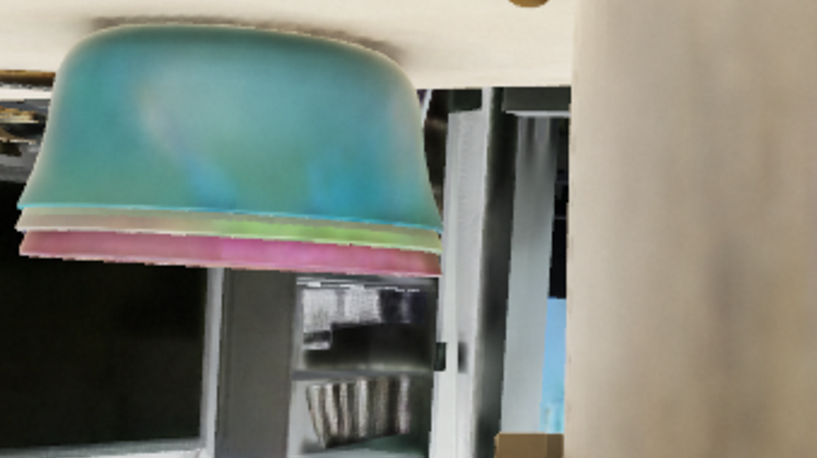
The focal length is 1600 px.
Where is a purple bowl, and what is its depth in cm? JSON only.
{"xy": [66, 247], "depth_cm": 42.0}
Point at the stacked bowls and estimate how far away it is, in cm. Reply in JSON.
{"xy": [230, 222], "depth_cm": 41.1}
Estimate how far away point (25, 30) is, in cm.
46.2
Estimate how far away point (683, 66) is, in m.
0.113
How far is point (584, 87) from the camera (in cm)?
12.7
